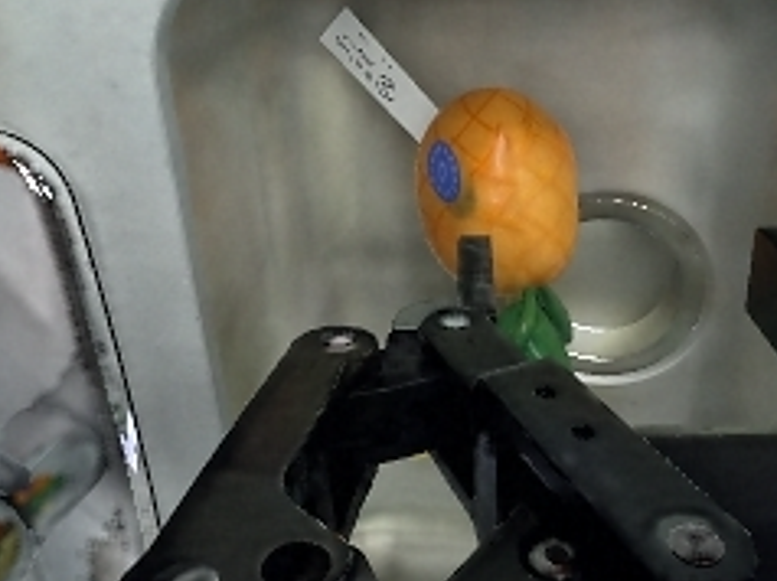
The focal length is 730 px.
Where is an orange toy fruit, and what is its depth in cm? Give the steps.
Position in the image: (475, 161)
Edge pixels: (418, 212), (565, 134)
Apparent size = √((565 - 418)² + (212 - 134)²) = 166 px
True size ≈ 7.8 cm
Distance from the camera = focal length × true size / apparent size = 730 × 7.8 / 166 = 34.3 cm
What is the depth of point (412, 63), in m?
0.38
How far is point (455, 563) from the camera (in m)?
0.48
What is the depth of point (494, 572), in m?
0.08
